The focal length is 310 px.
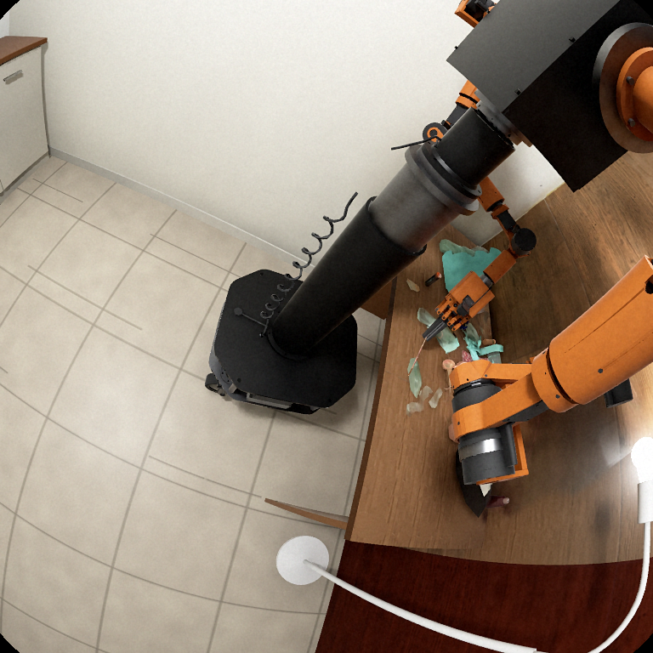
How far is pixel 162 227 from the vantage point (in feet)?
4.62

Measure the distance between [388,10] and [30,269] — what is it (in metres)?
1.80

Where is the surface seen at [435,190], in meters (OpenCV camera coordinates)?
(0.171, -0.213, 0.430)

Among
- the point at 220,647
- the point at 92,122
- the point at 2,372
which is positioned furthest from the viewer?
the point at 92,122

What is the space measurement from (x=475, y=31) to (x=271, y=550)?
5.471 feet

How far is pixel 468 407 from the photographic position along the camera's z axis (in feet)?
0.99

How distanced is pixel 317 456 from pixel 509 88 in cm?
139.9

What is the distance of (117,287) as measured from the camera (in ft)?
3.88

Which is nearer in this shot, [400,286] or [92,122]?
[400,286]

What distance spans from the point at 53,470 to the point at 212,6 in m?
1.80

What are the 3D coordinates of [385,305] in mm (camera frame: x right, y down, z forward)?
(336, -118, 1731)

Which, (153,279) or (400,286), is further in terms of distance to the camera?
(153,279)

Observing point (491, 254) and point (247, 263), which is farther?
point (247, 263)

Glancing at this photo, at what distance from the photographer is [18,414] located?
75.8 centimetres

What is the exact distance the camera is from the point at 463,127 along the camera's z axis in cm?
37.4

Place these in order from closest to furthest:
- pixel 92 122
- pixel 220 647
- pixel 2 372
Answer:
pixel 220 647 → pixel 2 372 → pixel 92 122

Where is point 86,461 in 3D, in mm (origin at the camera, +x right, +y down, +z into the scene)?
(-920, 516, 852)

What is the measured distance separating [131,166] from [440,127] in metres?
1.54

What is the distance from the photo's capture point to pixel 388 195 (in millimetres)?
515

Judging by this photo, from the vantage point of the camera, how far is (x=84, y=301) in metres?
1.08

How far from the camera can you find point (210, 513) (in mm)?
1003

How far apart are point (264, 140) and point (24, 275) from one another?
4.252 ft

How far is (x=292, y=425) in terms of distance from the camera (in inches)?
52.03
